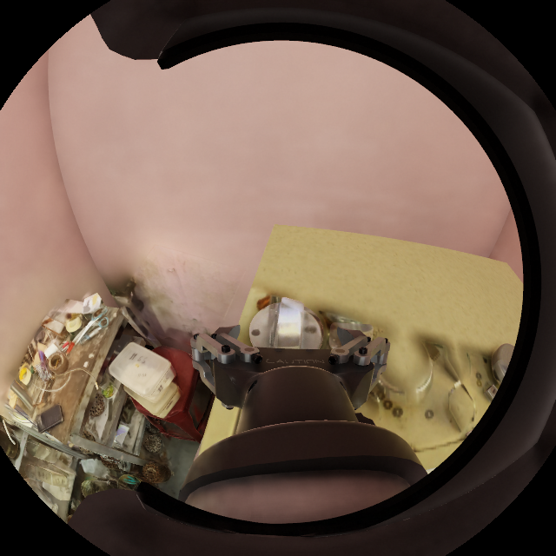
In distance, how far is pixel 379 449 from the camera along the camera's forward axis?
3.2 cm

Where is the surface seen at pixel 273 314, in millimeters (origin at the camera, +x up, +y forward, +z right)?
(-43, 258, -6)

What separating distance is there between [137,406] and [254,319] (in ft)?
2.979

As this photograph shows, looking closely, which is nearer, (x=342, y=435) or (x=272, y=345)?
(x=342, y=435)

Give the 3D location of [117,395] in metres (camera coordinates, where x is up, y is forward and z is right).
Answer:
(-0.537, 0.735, -0.731)

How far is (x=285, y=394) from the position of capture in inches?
2.70

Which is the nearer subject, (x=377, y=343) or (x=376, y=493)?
(x=376, y=493)

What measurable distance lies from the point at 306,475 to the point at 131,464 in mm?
1494

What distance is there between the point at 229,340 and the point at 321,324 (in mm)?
141

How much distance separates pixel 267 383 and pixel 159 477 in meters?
1.357

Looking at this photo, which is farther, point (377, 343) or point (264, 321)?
point (264, 321)

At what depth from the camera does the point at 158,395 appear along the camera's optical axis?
675mm

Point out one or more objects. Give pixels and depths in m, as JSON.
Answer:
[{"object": "white plastic boxes", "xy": [155, 372], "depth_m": 0.695}, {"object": "plastic box", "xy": [162, 411], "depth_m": 0.668}]

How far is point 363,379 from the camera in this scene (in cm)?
10.4

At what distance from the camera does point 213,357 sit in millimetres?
153

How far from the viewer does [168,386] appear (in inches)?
29.01

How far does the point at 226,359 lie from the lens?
0.369 feet

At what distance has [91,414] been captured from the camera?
24.14 inches
